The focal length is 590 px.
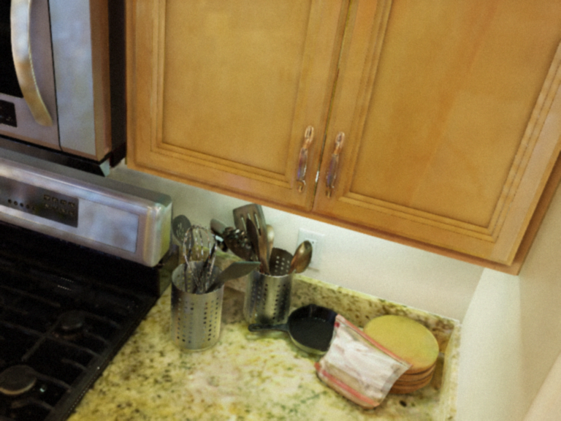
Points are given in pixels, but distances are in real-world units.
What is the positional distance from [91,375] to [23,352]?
7.83 inches

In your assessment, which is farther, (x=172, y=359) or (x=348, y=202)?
(x=172, y=359)

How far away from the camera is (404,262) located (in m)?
1.453

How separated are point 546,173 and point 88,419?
3.282 ft

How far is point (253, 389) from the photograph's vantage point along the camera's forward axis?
135.2 cm

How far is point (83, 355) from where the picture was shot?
1.396 m

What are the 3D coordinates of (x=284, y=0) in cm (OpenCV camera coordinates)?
(0.6, -32.3, 90.7)

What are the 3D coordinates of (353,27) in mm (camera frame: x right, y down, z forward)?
(110, -274, 886)

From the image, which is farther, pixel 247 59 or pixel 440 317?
pixel 440 317

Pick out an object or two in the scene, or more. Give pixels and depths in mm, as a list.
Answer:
- dark brown utensil [250, 227]: 1404 mm
- small black pan [315, 331]: 1528 mm
- pasta server [229, 235]: 1411 mm
- utensil holder [252, 312]: 1494 mm
- zip bag [366, 378]: 1341 mm
- stove grate [90, 372]: 1313 mm

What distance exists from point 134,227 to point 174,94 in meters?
0.499

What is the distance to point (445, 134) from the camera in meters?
0.938

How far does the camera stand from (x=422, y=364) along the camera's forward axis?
1.375 metres

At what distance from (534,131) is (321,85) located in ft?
1.088

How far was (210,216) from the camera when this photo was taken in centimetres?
156.2

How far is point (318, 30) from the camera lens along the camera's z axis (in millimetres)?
904

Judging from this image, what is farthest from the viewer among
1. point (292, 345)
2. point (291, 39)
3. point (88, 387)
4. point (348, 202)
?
point (292, 345)

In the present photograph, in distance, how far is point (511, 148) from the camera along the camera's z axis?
0.919 metres
